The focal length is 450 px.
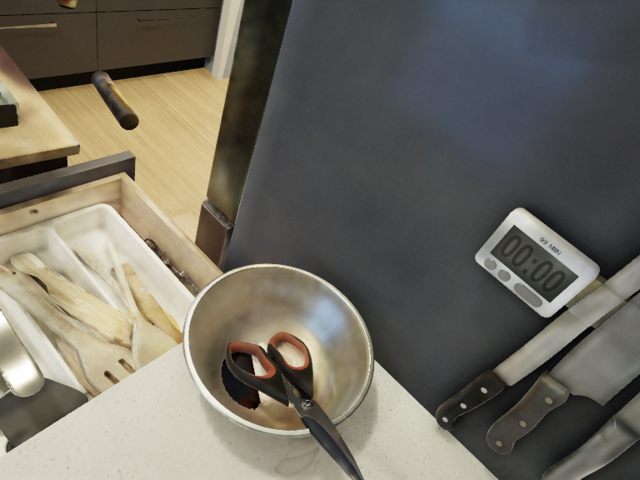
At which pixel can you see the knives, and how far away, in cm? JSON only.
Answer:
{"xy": [541, 352], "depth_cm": 40.1}

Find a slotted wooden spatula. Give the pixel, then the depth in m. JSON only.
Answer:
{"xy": [100, 358], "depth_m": 0.549}

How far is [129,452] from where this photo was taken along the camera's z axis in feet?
1.349

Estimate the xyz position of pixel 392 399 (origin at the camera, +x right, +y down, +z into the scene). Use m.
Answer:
(0.087, 0.191, 0.536)

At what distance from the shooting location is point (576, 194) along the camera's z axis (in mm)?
343

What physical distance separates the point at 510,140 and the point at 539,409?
0.248 m

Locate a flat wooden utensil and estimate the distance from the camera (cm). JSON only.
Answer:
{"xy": [60, 293], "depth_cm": 62.8}

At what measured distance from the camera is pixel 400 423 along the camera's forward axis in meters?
0.518

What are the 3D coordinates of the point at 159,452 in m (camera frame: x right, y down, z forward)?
(-0.150, 0.198, 0.420)

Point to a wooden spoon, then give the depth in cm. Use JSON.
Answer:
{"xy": [149, 350], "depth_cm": 56.3}

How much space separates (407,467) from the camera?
48.5cm

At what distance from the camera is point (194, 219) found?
6.178ft

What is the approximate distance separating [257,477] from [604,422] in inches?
12.65

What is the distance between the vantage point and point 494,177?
14.89 inches

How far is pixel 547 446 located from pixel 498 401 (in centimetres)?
5.9

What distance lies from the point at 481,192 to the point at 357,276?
0.189m

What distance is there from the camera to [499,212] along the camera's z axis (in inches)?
15.24

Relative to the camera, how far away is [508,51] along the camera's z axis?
33.5cm

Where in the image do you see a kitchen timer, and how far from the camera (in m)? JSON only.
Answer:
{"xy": [545, 282], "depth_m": 0.358}

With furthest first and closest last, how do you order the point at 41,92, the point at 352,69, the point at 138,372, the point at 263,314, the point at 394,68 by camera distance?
the point at 41,92, the point at 263,314, the point at 138,372, the point at 352,69, the point at 394,68

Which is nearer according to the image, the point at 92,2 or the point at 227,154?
the point at 227,154

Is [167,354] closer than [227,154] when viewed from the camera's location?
Yes
